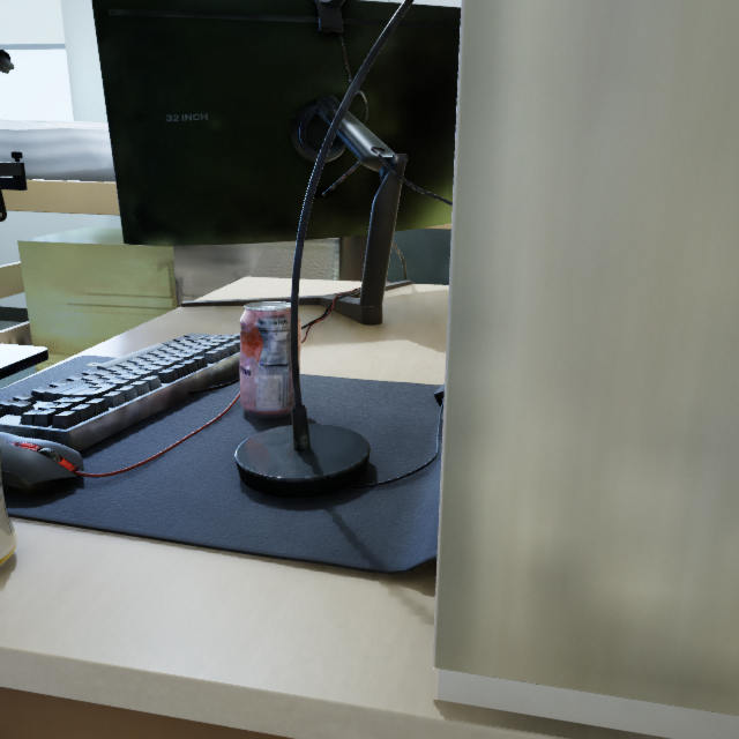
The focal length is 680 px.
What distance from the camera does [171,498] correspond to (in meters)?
0.565

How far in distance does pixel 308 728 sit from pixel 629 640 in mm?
177

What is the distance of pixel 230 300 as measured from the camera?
1279 mm

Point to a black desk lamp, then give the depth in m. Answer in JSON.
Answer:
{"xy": [304, 445], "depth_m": 0.603}

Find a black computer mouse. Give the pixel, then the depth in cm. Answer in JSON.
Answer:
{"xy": [36, 476], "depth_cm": 56.0}

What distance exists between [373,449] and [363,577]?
0.656 ft

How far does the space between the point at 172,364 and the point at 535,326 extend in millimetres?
599

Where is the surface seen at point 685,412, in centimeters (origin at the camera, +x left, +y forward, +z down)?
(-13.6, 29.0, 1.9)

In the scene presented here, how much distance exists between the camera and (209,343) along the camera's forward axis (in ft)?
2.977

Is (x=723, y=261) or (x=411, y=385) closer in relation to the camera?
(x=723, y=261)

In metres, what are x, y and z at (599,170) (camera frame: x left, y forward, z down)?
(-0.092, 0.269, -0.079)

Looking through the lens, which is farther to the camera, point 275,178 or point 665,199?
point 275,178

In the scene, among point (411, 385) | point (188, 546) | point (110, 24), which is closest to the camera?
point (188, 546)

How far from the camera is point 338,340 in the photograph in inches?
41.73

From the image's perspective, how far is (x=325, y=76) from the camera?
3.927 feet

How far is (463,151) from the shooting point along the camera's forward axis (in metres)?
0.278

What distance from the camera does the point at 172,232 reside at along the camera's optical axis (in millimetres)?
1224

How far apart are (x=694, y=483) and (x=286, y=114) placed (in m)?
1.063

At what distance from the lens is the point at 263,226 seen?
1.255m
